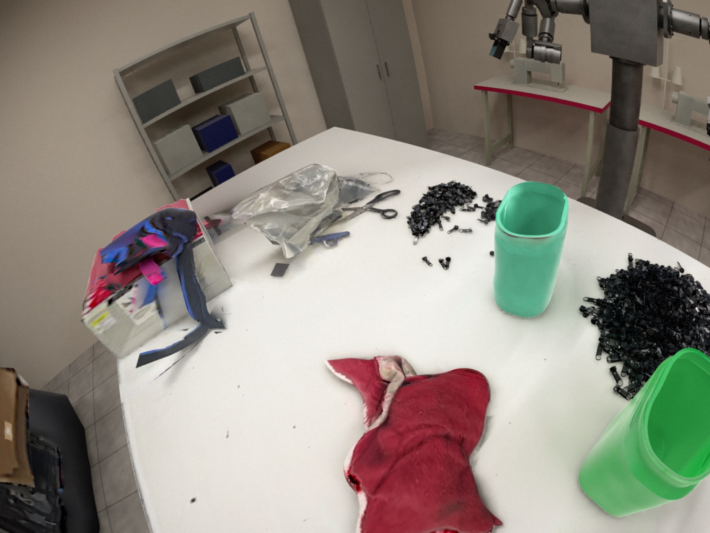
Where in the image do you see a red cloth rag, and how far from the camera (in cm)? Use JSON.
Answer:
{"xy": [402, 438], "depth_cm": 39.9}

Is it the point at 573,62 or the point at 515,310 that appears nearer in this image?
the point at 515,310

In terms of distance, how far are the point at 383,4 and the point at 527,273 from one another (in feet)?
9.60

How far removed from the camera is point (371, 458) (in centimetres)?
38.7

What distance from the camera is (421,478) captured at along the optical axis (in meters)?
0.35

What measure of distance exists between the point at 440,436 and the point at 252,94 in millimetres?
2559

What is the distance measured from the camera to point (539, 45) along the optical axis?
0.94 metres

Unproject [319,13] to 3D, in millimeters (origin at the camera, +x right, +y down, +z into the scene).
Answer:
(-278, -1965, 2070)

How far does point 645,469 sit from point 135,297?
3.094 ft

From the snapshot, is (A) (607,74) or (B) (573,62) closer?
(A) (607,74)

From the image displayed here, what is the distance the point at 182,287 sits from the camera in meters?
0.69

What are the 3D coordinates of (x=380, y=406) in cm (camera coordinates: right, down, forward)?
(3.9, 20.9, 47.0)

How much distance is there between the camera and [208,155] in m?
2.09

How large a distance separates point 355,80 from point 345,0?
0.71 metres

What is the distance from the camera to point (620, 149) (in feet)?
3.35

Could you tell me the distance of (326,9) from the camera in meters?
2.03

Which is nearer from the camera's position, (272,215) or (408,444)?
(408,444)

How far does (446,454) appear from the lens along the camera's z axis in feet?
1.25

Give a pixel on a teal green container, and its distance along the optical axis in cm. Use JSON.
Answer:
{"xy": [541, 206], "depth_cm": 56.1}
